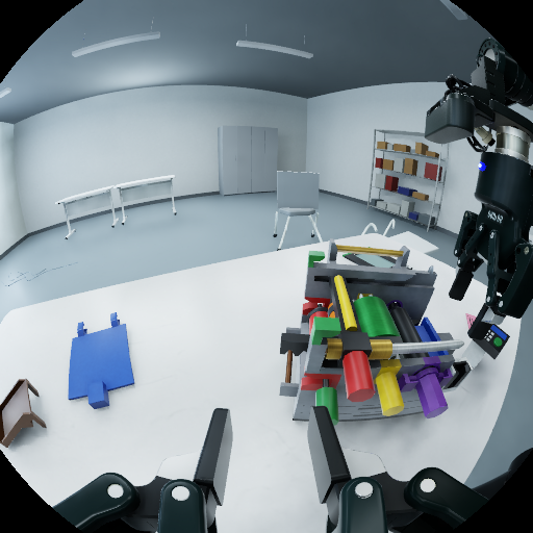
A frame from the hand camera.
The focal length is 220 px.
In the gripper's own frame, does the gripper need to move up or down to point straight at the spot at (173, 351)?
down
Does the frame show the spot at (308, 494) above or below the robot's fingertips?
Below
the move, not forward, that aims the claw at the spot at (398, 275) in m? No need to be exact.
right: 0.14 / up: 0.04
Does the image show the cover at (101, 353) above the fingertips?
Yes
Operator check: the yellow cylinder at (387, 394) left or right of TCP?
right
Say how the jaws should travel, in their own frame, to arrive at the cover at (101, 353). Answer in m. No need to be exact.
left: 0.24 / down: 0.08 / forward: 0.16
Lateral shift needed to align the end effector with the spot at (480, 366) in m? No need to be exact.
right: 0.34
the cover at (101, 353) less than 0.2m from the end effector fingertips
No
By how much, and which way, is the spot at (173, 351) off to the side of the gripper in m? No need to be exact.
left: 0.13
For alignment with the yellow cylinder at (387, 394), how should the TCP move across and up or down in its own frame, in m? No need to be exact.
right: 0.09 / down: 0.03
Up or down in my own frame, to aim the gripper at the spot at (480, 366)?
down
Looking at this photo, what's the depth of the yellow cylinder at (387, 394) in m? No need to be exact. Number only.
0.13
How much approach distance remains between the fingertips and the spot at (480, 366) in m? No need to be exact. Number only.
0.12
